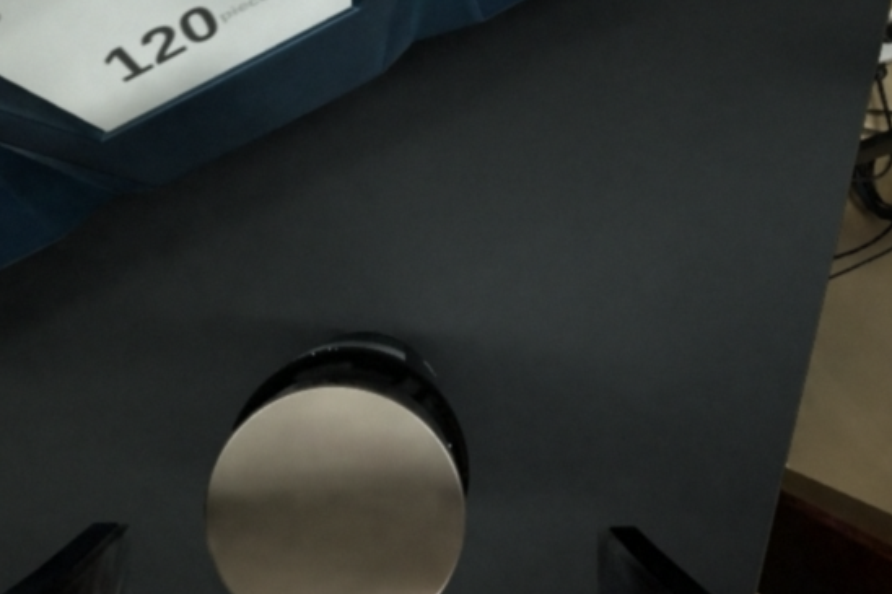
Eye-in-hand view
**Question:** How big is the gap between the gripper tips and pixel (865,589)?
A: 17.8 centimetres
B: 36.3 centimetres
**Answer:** B: 36.3 centimetres

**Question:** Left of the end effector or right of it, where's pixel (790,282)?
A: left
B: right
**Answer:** B: right

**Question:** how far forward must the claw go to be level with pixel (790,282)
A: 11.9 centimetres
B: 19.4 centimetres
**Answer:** A: 11.9 centimetres

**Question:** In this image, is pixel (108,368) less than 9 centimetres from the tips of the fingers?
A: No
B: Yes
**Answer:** A: No

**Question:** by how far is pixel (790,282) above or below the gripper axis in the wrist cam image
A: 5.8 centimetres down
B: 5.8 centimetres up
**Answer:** B: 5.8 centimetres up

